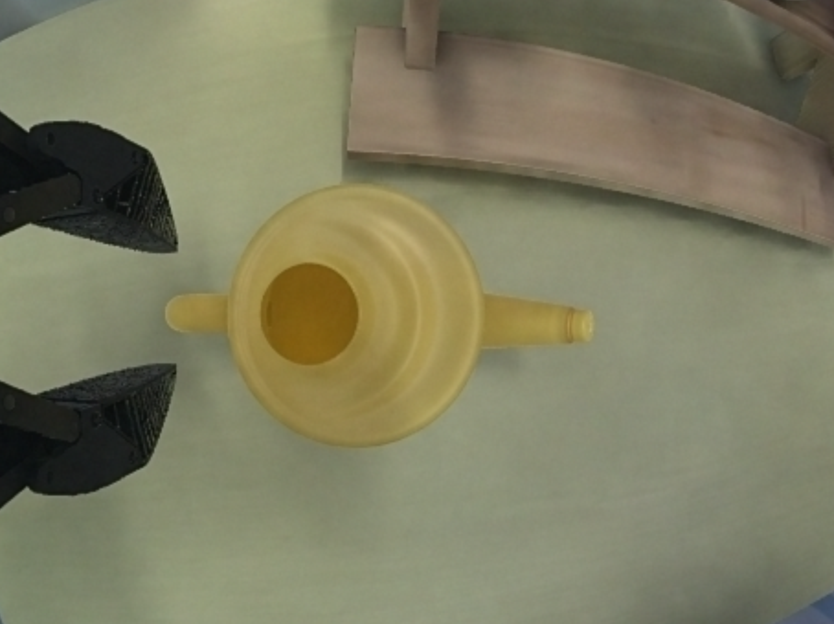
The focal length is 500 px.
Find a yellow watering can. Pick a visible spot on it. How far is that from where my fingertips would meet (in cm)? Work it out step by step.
Where the fingertips would meet: pixel (168, 308), depth ≈ 19.1 cm
Yellow watering can: pixel (309, 316), depth ≈ 29.1 cm
Forward = object depth - fingertip depth = 29.1 - 19.1 = 10.0 cm
Right of the fingertips ≈ 4.7 cm
Down from the fingertips ≈ -0.7 cm
Total distance = √(forward² + right² + down²) = √(10.0² + 4.7² + (-0.7)²) = 11.1 cm
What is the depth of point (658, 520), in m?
0.32
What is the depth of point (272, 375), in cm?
18.0
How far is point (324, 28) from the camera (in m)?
0.27
